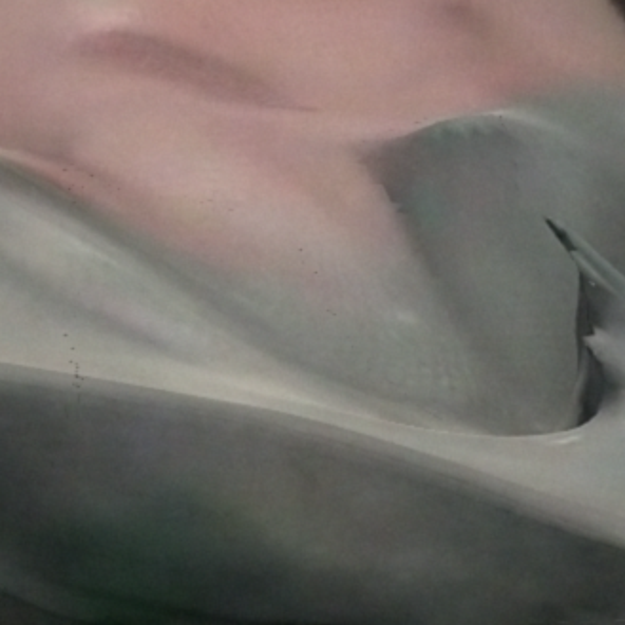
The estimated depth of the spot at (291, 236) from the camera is 53.6 cm.
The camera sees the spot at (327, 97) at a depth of 56.8 cm.
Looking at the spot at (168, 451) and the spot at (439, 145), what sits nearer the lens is the spot at (168, 451).
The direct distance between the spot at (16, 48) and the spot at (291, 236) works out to 6.2 cm.
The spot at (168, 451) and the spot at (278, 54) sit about 17.0 cm from each other.
